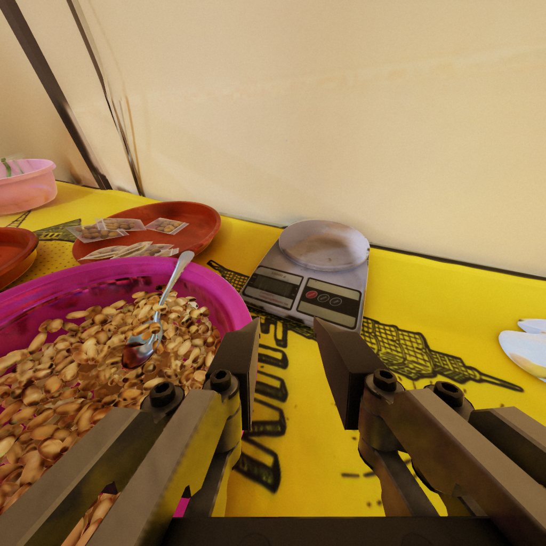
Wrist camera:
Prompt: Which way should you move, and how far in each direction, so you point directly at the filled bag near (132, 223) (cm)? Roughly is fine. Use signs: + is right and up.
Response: (-30, 7)

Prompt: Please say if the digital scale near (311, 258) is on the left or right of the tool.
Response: right

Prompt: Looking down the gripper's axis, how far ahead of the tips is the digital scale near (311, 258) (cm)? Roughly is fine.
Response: 19

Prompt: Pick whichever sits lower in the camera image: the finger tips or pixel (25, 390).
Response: pixel (25, 390)

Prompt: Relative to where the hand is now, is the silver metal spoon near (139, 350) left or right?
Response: left

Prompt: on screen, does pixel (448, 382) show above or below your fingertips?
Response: below

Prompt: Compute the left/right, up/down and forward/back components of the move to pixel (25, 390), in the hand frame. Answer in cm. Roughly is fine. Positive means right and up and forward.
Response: (-21, -8, 3)

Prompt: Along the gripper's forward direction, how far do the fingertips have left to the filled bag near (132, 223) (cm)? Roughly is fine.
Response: 32

